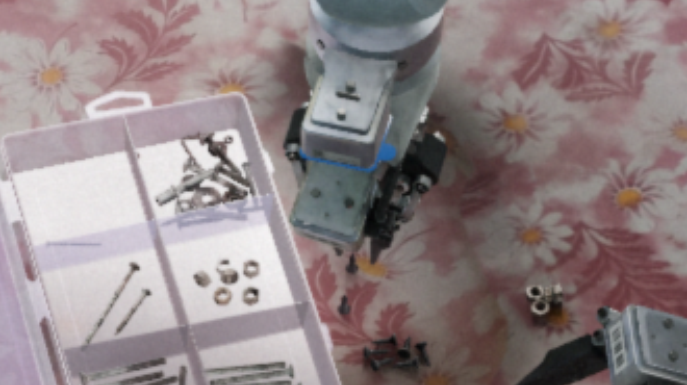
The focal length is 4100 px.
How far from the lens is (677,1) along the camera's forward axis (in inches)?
104.78

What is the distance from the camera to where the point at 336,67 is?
7.391 feet

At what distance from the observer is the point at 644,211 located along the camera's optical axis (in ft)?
8.416

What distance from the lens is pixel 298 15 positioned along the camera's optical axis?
2.646m

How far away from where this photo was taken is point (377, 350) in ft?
8.186

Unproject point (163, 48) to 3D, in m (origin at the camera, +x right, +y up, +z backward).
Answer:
(-0.115, 0.092, -2.628)

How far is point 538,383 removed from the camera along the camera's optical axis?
7.263 feet

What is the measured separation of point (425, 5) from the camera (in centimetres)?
221.1

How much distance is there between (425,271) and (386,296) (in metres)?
0.031

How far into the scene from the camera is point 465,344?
2505 millimetres

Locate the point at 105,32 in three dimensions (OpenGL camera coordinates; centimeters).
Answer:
(-15.3, 10.3, -263.4)

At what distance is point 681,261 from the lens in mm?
2544

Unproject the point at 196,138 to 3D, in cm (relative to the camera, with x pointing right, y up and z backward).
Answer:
(-9.2, 3.4, -258.1)
